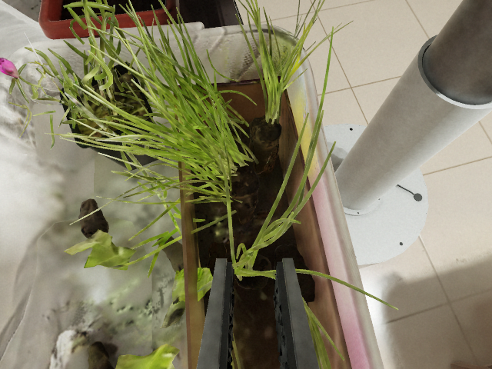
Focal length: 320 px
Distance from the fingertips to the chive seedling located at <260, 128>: 15.6 centimetres.
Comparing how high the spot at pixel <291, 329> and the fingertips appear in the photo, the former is lower.
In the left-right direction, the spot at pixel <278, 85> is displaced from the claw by 2.3 centimetres to the right.
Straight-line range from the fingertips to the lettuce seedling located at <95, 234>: 19.1 centimetres.
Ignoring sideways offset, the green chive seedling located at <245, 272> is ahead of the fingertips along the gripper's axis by 6.1 centimetres.
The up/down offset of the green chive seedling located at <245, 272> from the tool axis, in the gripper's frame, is 6.0 centimetres down.
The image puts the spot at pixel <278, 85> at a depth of 26.1 centimetres.
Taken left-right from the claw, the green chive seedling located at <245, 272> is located 0.4 centimetres to the left.
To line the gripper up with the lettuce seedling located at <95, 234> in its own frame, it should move 13.0 centimetres to the left and 7.6 centimetres down.
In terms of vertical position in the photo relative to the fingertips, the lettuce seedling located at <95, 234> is further up.
